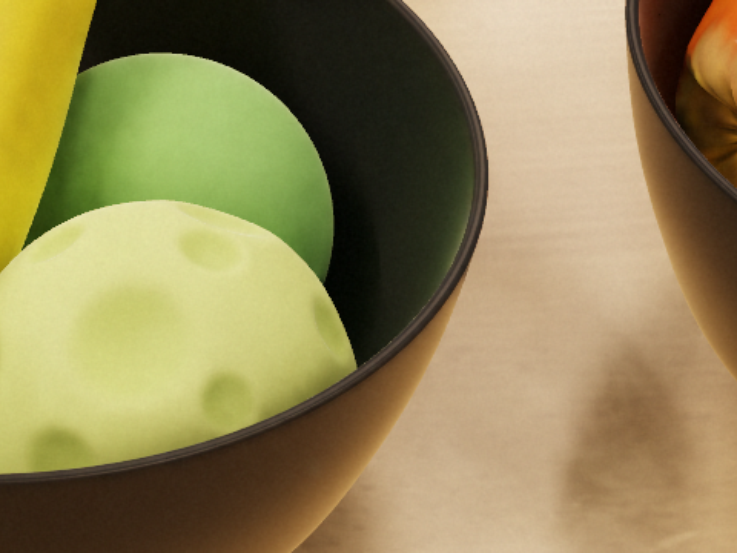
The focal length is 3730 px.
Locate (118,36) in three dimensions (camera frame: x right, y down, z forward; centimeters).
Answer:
(-4.6, -4.4, 68.7)

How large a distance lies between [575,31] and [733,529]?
0.490 feet

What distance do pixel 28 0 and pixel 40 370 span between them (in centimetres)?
6.7

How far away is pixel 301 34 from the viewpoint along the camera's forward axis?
0.669 m

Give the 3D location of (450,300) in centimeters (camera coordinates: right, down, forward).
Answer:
(1.3, 0.4, 59.1)

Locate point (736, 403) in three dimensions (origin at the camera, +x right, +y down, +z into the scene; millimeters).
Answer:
(66, 23, 676)

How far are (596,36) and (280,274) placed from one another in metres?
0.197

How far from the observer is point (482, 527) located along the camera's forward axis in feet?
2.114

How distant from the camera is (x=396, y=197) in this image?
2.135 feet

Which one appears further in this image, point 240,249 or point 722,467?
point 722,467

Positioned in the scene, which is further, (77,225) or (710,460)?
(710,460)

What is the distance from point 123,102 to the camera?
2.057 ft

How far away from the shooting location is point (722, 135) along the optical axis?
0.678 metres

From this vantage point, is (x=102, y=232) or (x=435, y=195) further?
(x=435, y=195)

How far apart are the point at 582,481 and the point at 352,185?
6.6 centimetres

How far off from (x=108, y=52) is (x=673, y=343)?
117 mm

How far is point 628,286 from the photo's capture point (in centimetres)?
70.0

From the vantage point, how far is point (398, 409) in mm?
597

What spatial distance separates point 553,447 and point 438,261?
0.053m

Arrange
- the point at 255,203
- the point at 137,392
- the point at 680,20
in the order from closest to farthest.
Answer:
the point at 137,392, the point at 255,203, the point at 680,20

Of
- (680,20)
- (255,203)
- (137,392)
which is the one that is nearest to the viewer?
(137,392)

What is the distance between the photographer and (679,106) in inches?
26.79

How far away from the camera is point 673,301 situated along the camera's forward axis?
2.288 feet
